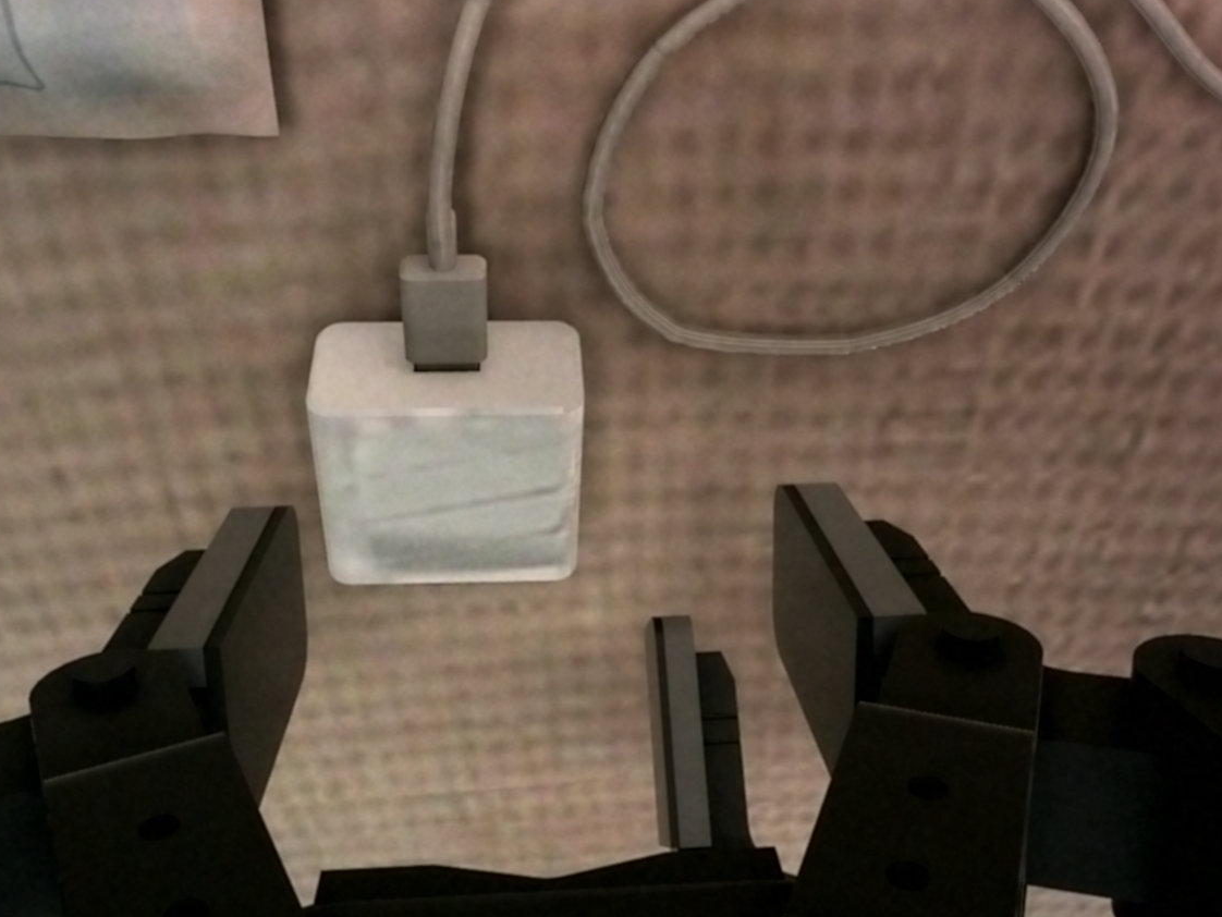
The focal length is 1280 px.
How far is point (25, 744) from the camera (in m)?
0.11
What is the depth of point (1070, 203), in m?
0.24
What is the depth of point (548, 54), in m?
0.22
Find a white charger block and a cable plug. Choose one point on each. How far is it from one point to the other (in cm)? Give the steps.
White charger block: pixel (450, 484), depth: about 24.8 cm
Cable plug: pixel (430, 338), depth: about 23.8 cm
Gap in the image plane: about 2.9 cm
Depth gap = 24.8 - 23.8 = 1.0 cm
Distance = sqrt(gap in the image plane^2 + depth gap^2) = sqrt(2.9^2 + 1.0^2) = 3.1 cm
